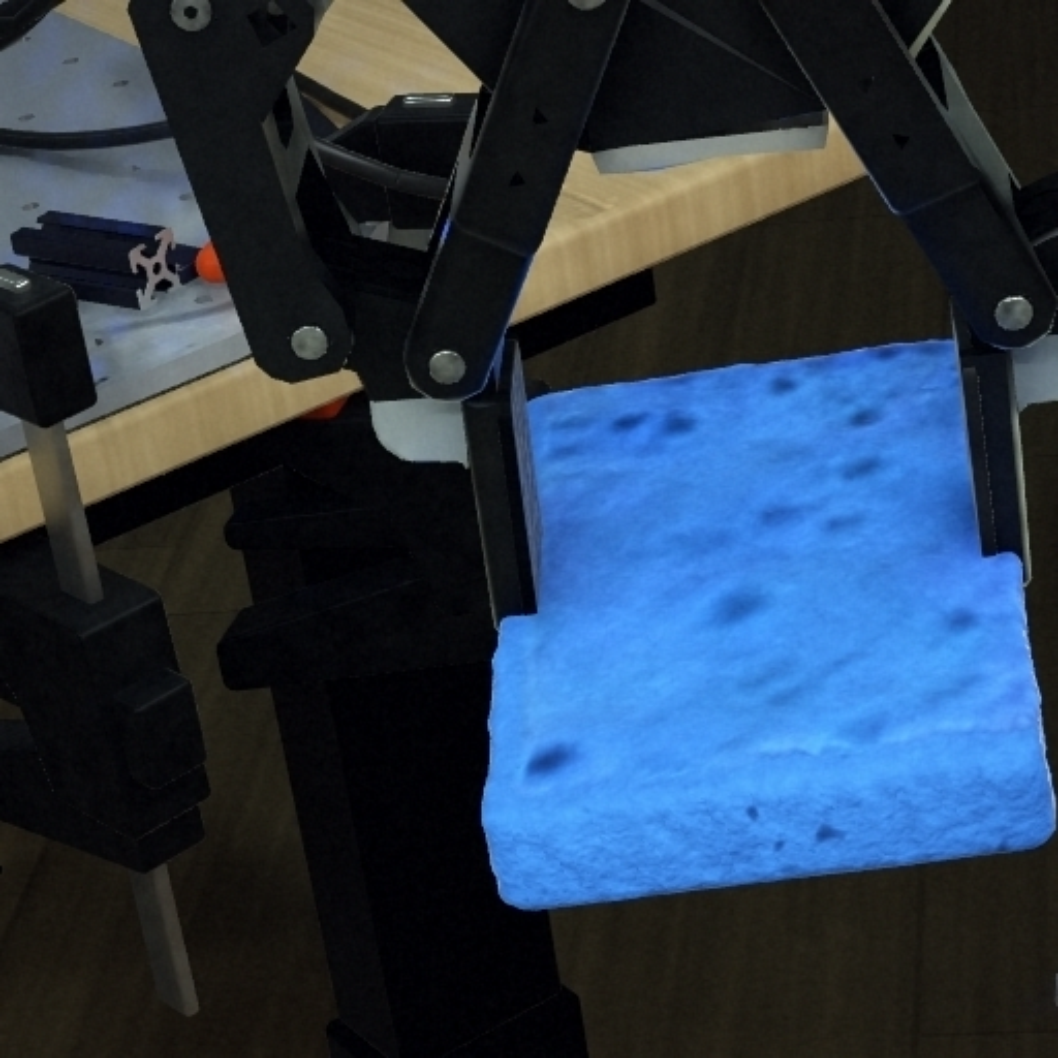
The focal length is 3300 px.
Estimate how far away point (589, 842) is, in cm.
41.6
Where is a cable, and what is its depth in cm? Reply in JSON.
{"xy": [67, 143], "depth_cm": 116.0}
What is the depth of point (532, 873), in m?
0.418
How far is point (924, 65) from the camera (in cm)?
43.6
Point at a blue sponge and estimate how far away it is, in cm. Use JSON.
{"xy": [730, 664], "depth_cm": 43.7}
